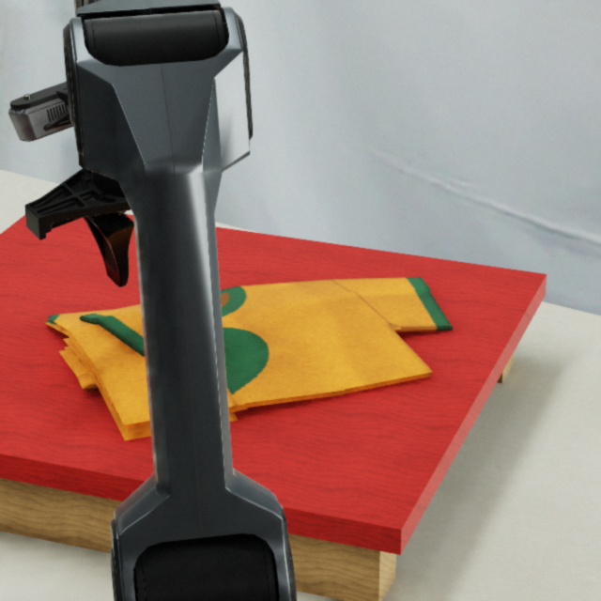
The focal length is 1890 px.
What is the depth value of the point at [186, 437]? Answer in metres. Answer in JSON. Answer: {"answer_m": 1.00}
I'd like the distance from the camera to the point at [531, 367]. Answer in metres. Answer in JSON. Answer: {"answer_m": 1.62}
Can you tell how far the point at [568, 466] is from the camera? Answer in metres. Answer in JSON. Answer: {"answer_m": 1.47}
Is the camera more than 0.7 m away from the point at [410, 401]? Answer in JSON. Answer: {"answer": true}
Less than 3 m between the lens and the point at [313, 478]? Answer in JSON. Answer: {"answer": true}
